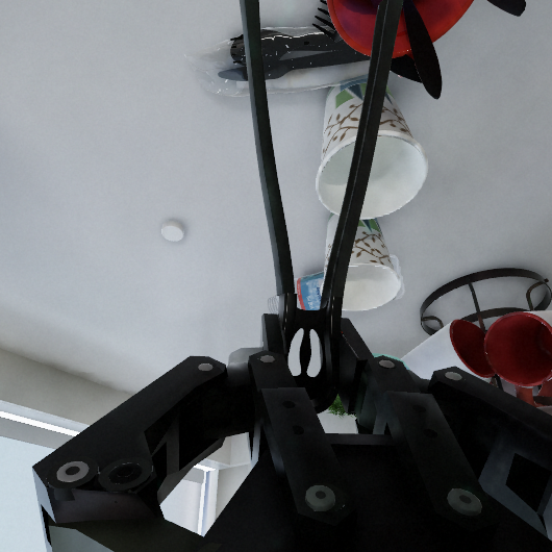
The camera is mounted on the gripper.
Input: The black spoon at <418, 35> - right of the hand or not?
1. Yes 2. No
Output: 1.
Input: What's the camera's distance to the black spoon at <418, 35>?
1. 13.5 centimeters 2. 26.1 centimeters
Output: 2.
